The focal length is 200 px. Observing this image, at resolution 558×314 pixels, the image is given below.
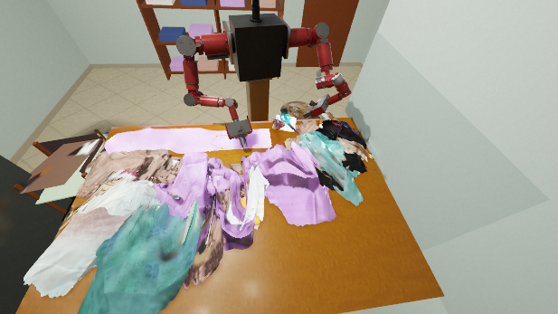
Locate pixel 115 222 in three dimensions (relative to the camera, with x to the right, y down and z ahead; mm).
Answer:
(-669, 267, 828)

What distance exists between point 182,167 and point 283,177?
0.51 m

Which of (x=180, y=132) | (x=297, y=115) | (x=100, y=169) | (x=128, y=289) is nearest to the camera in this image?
(x=128, y=289)

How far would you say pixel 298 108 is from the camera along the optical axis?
199.9 cm

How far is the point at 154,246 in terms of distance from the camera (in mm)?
848

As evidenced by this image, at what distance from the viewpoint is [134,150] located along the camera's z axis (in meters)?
1.16

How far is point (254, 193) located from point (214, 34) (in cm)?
90.9

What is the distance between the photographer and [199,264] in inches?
34.54

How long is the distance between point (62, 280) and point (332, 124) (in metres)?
1.46

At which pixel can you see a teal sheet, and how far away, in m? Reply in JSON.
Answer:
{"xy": [127, 267], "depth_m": 0.778}

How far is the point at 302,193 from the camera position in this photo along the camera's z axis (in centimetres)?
101.6

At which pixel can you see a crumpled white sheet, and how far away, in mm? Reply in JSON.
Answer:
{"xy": [65, 271], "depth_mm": 794}

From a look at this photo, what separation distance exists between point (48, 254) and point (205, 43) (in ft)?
3.91

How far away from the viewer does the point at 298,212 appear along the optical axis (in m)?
1.01

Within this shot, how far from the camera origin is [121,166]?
3.380 ft

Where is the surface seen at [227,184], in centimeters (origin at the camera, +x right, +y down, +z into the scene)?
(-26.9, 14.3, 106.5)

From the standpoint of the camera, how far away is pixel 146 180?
1.03 m

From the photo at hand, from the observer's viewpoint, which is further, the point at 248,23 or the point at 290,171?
the point at 248,23

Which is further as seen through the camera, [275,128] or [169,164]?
[275,128]
